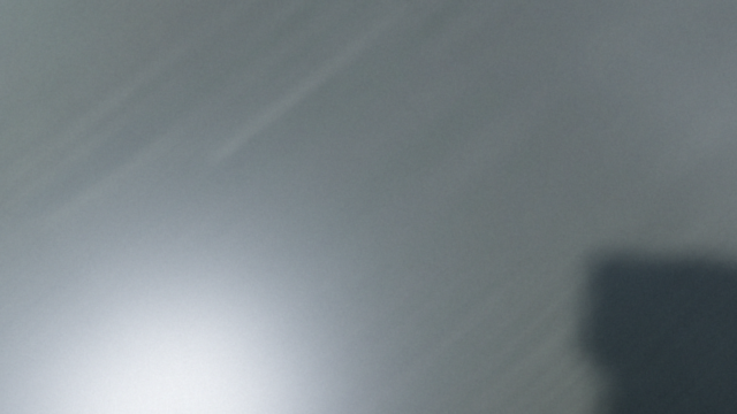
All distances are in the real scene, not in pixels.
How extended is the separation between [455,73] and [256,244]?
0.075 meters

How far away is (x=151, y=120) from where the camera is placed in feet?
0.531

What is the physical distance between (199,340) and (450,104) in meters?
0.094

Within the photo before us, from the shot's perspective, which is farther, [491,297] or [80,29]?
[80,29]

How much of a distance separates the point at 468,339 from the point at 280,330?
0.048 meters

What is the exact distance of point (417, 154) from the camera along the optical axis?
0.508 feet

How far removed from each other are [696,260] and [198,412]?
131mm

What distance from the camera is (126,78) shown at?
166 millimetres

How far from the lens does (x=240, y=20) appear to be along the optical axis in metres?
0.170

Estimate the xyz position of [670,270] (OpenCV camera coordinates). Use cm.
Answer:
(7.7, 1.6, 14.2)

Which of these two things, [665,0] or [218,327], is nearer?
[218,327]

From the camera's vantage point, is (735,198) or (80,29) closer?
(735,198)

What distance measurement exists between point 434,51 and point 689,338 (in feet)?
0.334

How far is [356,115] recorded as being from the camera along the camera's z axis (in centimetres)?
15.9

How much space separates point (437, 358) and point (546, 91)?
0.080m

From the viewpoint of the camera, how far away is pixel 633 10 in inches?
6.47

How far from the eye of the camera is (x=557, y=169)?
151 mm

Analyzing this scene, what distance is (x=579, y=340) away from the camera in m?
0.139

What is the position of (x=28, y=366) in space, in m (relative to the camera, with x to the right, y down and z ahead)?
(-0.088, 0.041, 0.144)

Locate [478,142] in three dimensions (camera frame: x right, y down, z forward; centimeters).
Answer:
(3.1, -1.8, 15.5)

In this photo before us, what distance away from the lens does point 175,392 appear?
0.140 metres
